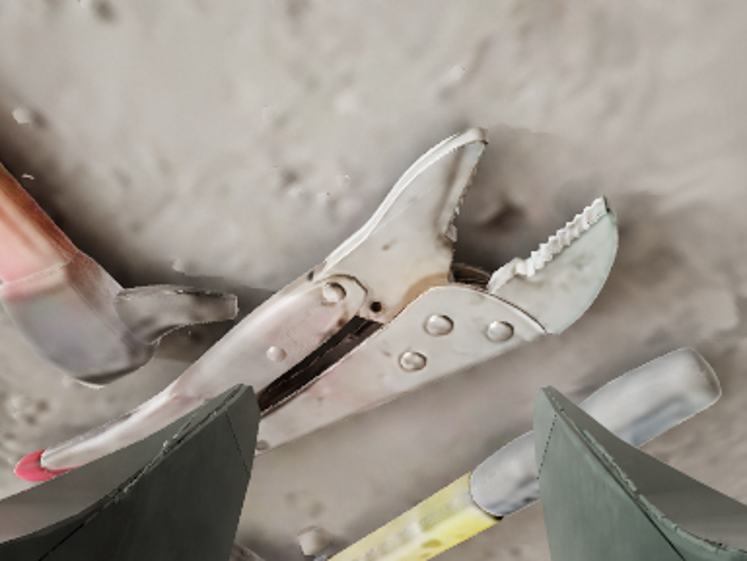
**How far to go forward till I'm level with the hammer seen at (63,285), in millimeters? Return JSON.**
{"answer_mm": 56}

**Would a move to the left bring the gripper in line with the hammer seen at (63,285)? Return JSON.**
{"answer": true}

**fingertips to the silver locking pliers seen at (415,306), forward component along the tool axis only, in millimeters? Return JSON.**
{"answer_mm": 56}

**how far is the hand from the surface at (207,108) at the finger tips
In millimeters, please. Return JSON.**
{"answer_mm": 96}

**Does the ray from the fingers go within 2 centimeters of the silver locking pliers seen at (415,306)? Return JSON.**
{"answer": false}

